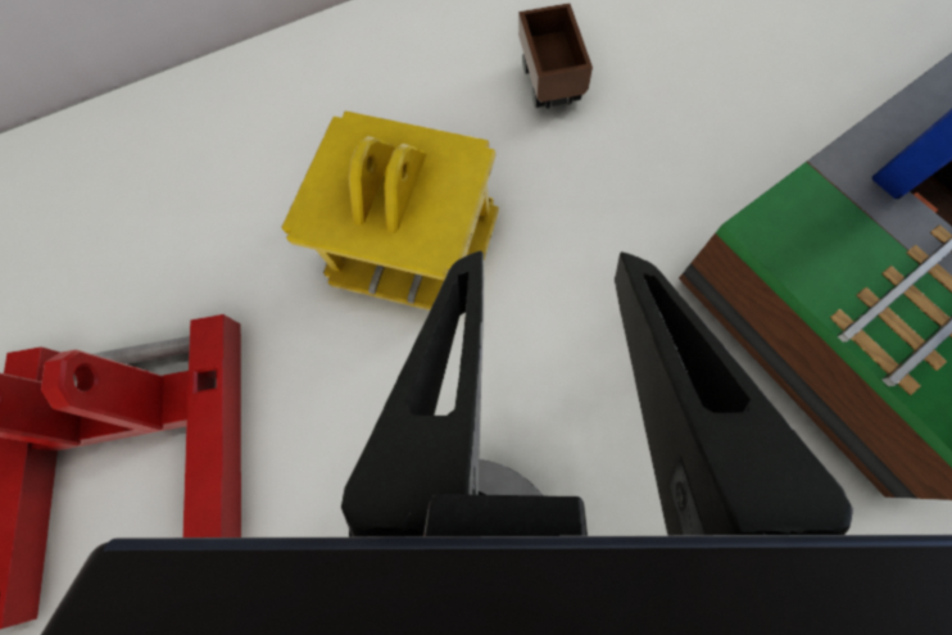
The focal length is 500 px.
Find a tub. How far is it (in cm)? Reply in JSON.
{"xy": [560, 81], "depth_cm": 23.4}
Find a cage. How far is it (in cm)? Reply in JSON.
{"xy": [363, 166], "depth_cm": 17.2}
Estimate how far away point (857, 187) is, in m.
0.181
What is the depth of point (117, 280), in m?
0.230
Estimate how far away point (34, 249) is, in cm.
23.6
